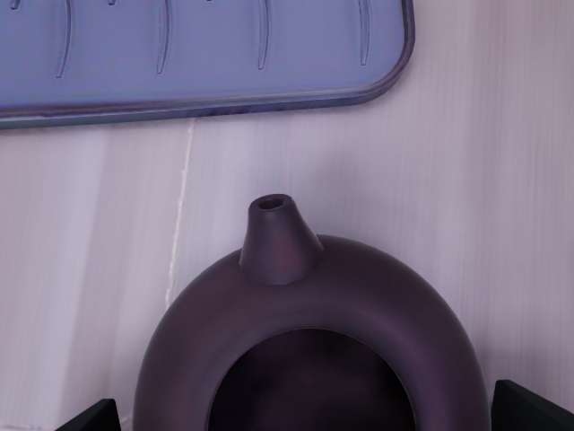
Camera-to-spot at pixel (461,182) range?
That's 14.2 cm.

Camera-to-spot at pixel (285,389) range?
That's 13.0 cm.

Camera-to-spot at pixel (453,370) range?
That's 8.8 cm.

